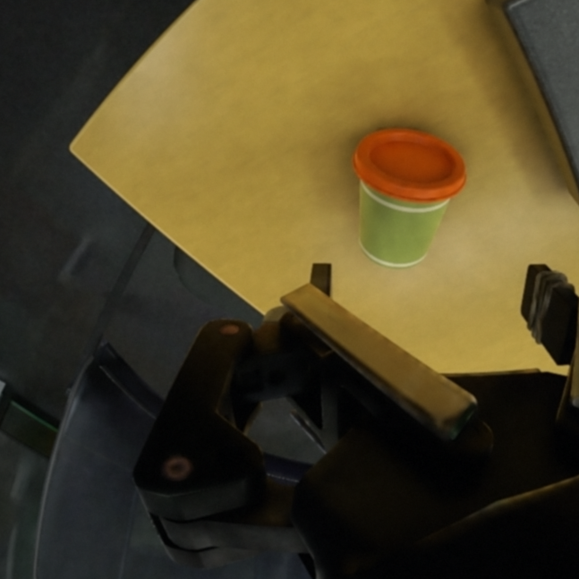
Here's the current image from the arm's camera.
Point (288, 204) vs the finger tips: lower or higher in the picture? higher
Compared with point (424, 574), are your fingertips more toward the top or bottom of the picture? top
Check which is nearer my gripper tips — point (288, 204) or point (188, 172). point (288, 204)
